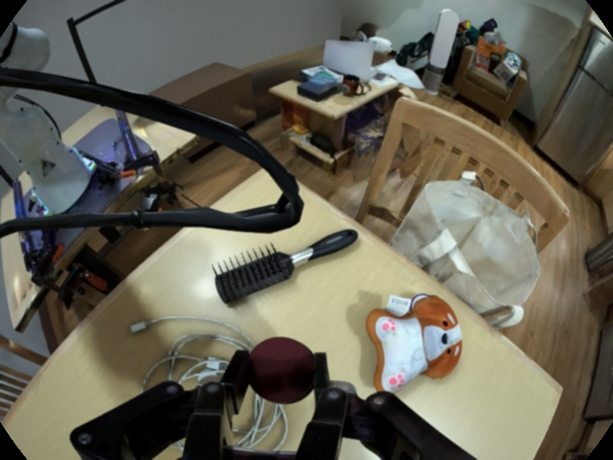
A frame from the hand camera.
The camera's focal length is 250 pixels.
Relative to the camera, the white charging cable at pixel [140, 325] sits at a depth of 0.296 meters.
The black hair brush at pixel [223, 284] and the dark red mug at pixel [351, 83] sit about 1.272 meters from each other.
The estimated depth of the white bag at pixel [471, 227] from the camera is 0.500 meters.
